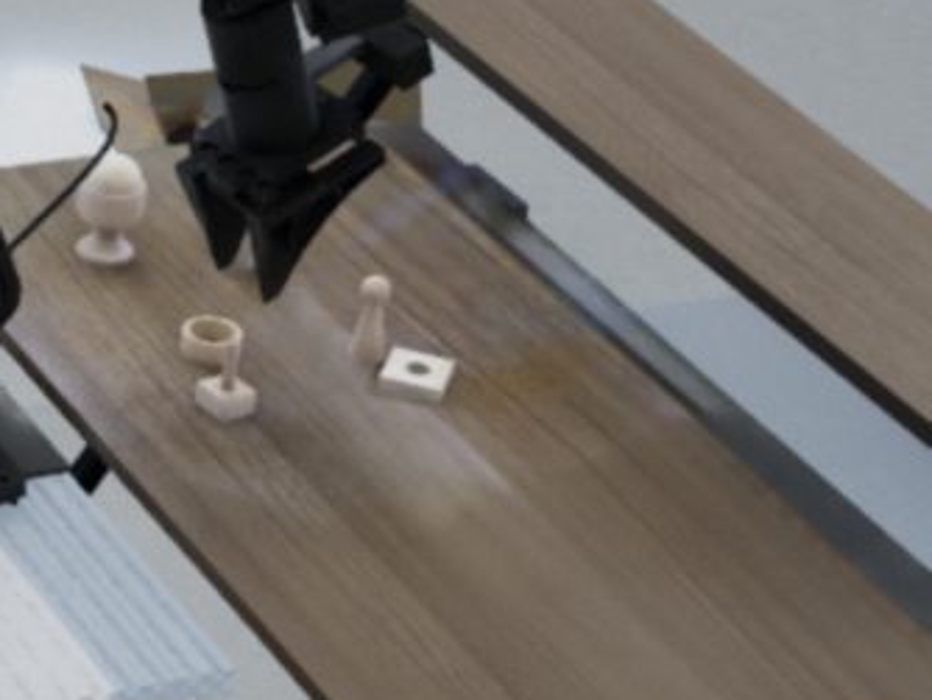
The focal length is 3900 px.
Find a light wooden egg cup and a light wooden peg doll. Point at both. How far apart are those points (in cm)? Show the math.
Light wooden egg cup: at (93, 204), depth ≈ 270.7 cm
Light wooden peg doll: at (366, 350), depth ≈ 264.2 cm
Offset across the image ≈ 21.1 cm
Depth offset = 270.7 − 264.2 = 6.5 cm
Total distance = √(offset across the image² + depth offset²) = √(21.1² + 6.5²) = 22.1 cm
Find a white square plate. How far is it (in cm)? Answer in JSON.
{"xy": [400, 375], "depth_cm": 261.8}
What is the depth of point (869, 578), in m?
2.467
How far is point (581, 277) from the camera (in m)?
2.791
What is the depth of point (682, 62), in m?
2.793
